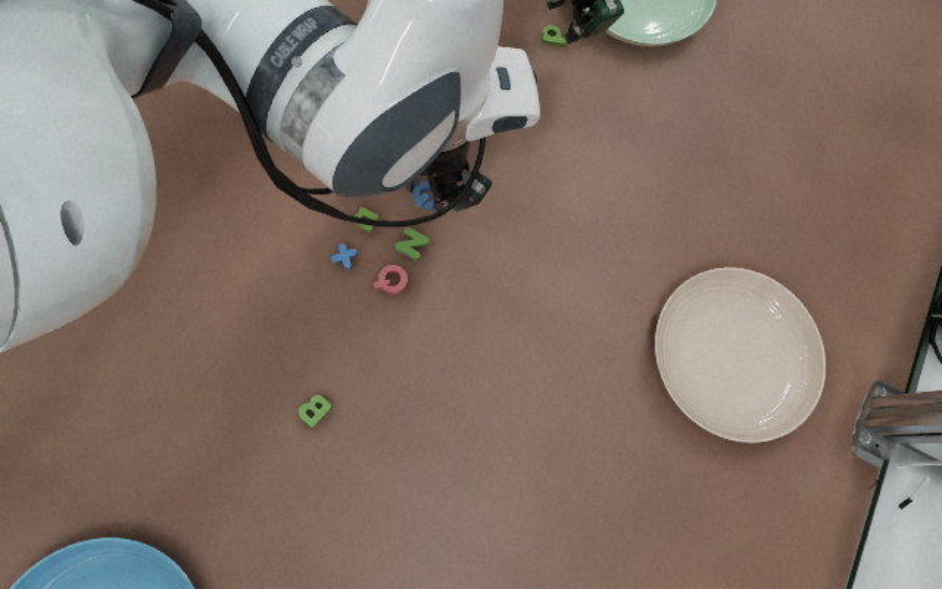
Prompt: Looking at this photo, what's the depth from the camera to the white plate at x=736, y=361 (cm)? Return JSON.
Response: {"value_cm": 75.3}

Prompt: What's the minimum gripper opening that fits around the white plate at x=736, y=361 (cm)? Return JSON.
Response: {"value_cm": 19.8}

